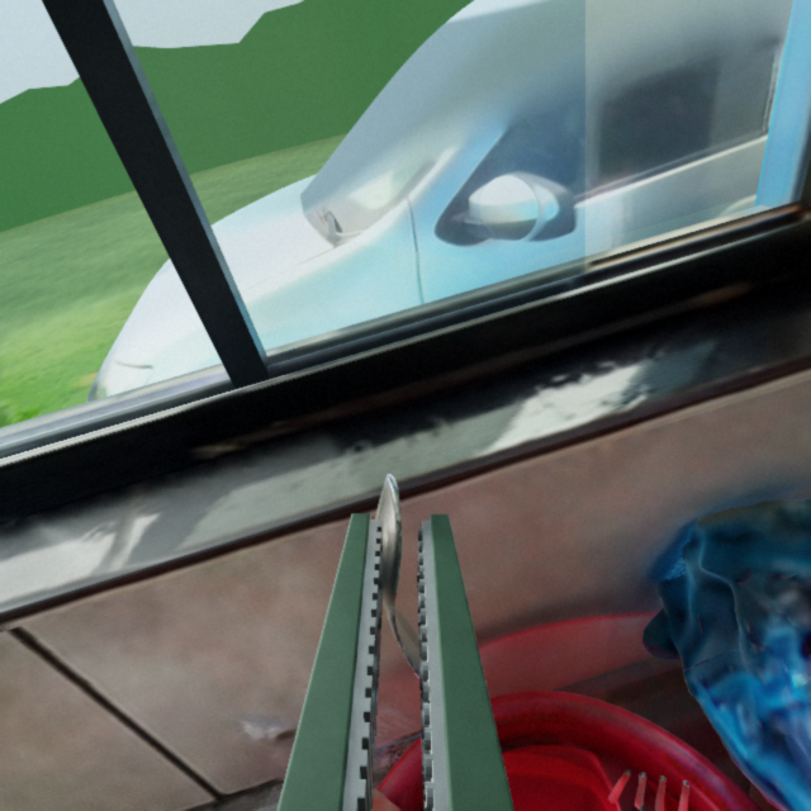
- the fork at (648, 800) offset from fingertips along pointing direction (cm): 0.9
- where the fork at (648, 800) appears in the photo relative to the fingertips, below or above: below
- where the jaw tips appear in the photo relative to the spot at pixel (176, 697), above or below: above
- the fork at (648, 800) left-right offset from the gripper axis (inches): 3.8 right
